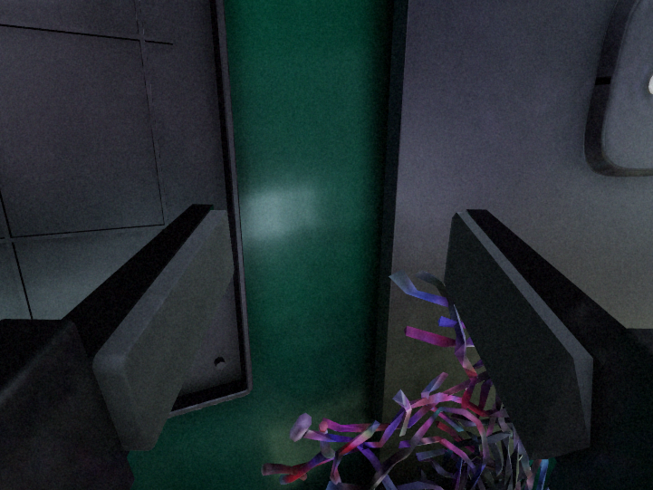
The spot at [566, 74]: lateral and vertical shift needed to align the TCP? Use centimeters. 8.5 centimetres to the right and 2.8 centimetres up
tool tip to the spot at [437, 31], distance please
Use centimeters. 8.5 centimetres
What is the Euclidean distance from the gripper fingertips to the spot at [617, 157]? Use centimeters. 14.2 centimetres
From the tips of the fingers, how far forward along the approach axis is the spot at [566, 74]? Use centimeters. 8.5 centimetres
